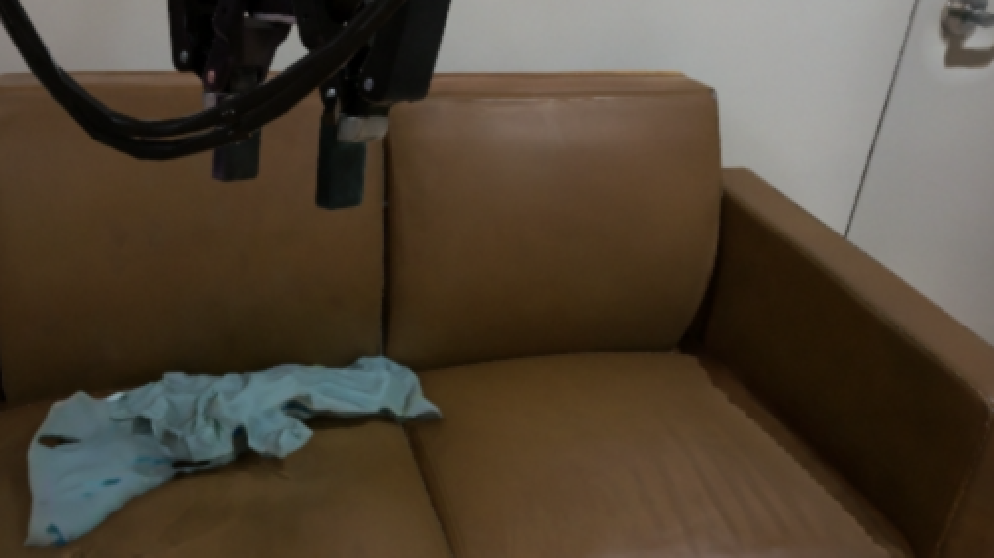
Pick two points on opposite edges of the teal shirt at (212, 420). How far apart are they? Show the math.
Actual size ≈ 57.0 cm
Opposite edges: (29, 482), (391, 360)
Size in pixels = √((391 − 29)² + (482 − 360)²) = 382 px
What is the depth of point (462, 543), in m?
1.122
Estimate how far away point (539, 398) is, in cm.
138.8
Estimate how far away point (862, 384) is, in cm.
124.3
